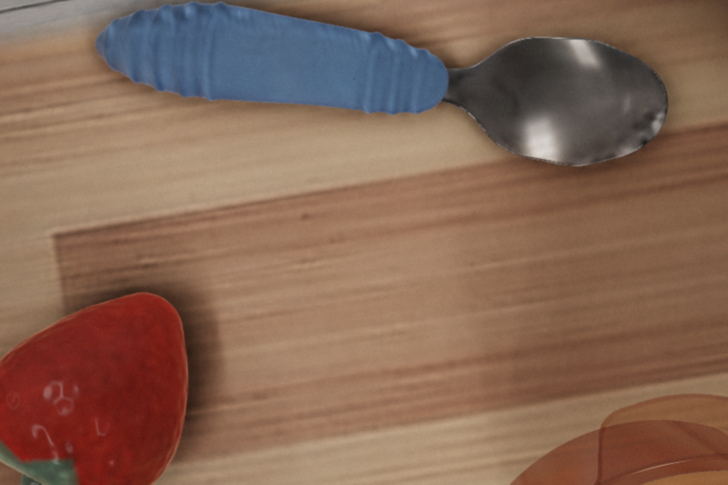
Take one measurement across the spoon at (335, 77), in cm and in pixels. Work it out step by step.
Real span ≈ 13.5 cm
Edge pixels: (99, 54), (667, 111)
Span in pixels = √((667 - 99)² + (111 - 54)²) = 571 px
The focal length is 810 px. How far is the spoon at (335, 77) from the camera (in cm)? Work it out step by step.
Depth = focal length · real span / span in pixels = 810 · 13.5 / 571 = 19.2 cm
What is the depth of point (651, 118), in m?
0.190
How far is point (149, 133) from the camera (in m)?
0.201
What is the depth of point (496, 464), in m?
0.198
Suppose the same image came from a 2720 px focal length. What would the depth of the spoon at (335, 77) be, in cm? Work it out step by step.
Depth = focal length · real span / span in pixels = 2720 · 13.5 / 571 = 64.3 cm
